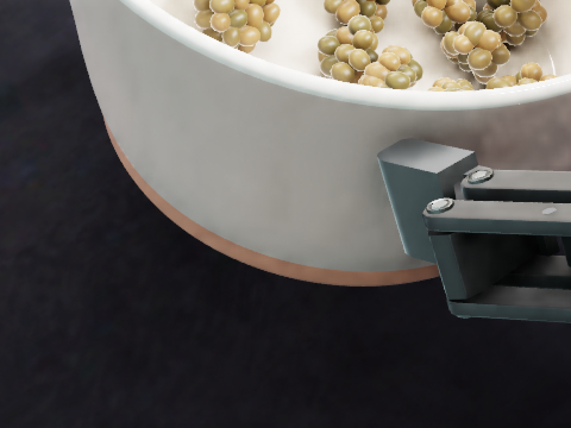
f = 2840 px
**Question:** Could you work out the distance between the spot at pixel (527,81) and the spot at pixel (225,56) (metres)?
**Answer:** 0.097

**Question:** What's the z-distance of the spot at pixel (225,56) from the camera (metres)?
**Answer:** 0.467

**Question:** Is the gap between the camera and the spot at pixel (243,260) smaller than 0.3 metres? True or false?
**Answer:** false

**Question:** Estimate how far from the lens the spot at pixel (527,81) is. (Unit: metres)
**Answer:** 0.545

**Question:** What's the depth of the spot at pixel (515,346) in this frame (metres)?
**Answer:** 0.595

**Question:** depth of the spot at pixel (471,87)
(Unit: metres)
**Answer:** 0.543

